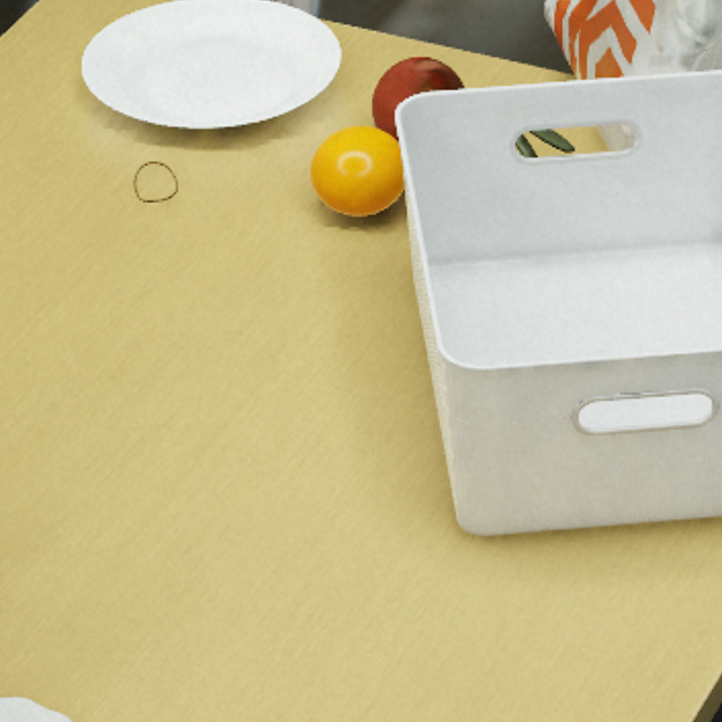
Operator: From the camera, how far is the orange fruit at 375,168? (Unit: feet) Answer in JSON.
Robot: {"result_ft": 10.3}
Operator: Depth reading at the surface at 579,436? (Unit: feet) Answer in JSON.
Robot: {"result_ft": 9.1}
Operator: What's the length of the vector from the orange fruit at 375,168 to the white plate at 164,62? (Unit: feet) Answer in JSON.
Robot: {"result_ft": 1.1}
